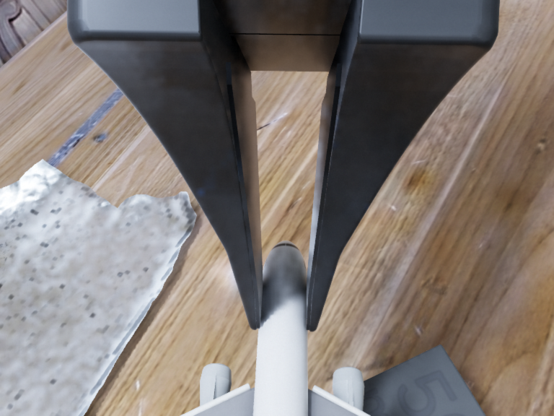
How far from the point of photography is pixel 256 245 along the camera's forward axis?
6.49 inches

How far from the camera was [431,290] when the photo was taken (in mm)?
317

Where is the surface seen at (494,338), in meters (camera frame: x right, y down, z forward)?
(0.107, 0.064, 0.287)

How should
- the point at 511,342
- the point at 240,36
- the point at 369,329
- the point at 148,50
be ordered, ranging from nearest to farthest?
the point at 148,50 < the point at 240,36 < the point at 511,342 < the point at 369,329

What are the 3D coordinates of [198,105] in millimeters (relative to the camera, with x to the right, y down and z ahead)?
(-15, -19, 111)

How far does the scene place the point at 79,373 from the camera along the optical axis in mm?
361

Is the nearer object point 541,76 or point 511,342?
point 511,342

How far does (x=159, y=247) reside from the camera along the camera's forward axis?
0.412m

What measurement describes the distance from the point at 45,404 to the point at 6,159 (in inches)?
12.28

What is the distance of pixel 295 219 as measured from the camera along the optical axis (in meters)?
0.388

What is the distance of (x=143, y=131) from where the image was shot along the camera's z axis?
52.8 cm

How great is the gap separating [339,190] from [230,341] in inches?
8.88

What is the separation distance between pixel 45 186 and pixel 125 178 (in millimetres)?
77

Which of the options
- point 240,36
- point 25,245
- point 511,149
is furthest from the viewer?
point 25,245

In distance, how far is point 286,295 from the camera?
0.180 meters

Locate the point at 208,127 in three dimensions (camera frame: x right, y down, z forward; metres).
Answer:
(-0.014, -0.016, 0.118)

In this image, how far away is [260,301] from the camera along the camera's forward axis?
0.585 feet

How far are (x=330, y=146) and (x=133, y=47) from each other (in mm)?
50

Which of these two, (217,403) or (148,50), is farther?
(217,403)

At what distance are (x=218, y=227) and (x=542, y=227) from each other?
237mm

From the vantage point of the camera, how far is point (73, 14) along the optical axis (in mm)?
86

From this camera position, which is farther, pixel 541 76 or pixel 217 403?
pixel 541 76
